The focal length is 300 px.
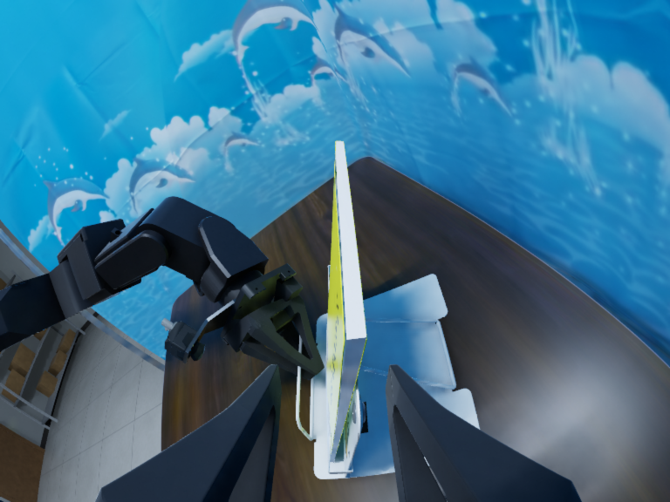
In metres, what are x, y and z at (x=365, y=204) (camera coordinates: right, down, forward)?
(0.052, -0.081, 0.520)

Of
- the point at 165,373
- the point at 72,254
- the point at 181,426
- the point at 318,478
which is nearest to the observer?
the point at 318,478

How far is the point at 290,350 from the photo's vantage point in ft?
0.90

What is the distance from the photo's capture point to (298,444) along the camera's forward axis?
0.28 metres

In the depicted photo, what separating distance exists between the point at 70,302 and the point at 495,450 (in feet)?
1.82

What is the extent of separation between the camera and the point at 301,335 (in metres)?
0.30

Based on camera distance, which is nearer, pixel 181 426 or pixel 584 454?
pixel 584 454

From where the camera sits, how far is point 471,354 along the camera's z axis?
25.4cm

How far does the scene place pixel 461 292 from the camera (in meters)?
0.31

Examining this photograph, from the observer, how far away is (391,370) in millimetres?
97

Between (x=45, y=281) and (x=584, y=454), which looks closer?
(x=584, y=454)

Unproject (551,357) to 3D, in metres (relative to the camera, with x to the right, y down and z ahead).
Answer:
(0.191, 0.094, 0.206)

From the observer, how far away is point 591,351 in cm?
18.5

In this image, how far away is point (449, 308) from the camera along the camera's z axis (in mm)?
301

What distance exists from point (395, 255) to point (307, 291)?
0.458 ft

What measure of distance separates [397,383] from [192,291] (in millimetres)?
670

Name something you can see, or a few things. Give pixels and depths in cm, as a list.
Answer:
- yellow book (349, 329): 9.0 cm

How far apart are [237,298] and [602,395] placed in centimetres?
33.4
